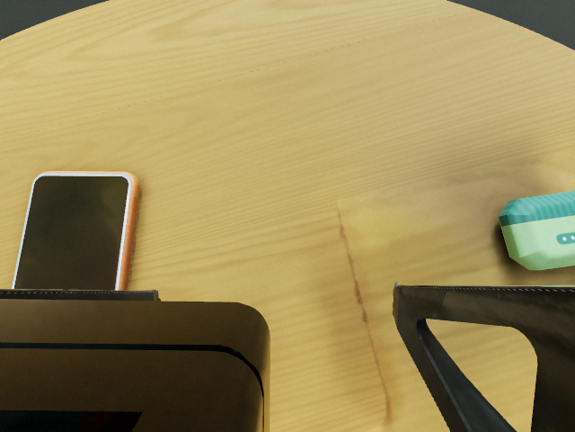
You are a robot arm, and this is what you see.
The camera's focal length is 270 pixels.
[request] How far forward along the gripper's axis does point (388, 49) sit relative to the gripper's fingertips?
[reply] 12.5 cm
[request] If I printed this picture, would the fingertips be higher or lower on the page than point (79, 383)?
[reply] higher
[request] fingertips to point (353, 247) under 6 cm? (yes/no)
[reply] no
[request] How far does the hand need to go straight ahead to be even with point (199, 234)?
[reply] 9.3 cm
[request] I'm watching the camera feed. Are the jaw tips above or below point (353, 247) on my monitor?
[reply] below
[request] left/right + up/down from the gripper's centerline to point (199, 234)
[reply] left by 6.1 cm, up by 1.1 cm
